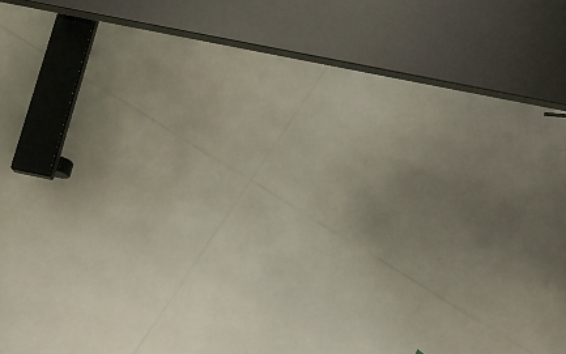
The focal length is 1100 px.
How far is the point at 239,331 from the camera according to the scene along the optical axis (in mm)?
1775

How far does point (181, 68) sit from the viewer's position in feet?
6.18

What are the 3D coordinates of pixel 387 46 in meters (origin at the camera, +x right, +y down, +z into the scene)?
(0.104, -0.130, 1.088)

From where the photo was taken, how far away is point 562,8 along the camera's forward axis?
110.2 centimetres

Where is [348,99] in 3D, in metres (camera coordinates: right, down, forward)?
(0.111, -0.131, 1.874)

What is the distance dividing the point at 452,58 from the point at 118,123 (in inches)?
35.00

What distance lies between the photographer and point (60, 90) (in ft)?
5.83

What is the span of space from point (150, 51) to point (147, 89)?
0.07m

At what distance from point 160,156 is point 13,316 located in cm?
33.7

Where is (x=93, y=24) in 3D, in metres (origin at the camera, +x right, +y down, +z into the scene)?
(-0.307, -0.249, 1.807)

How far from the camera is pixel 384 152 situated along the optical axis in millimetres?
1852

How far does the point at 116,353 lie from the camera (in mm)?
1764

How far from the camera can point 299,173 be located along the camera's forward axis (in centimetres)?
184.1

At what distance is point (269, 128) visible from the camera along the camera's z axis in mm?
1859

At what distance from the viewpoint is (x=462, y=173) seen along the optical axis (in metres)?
1.84
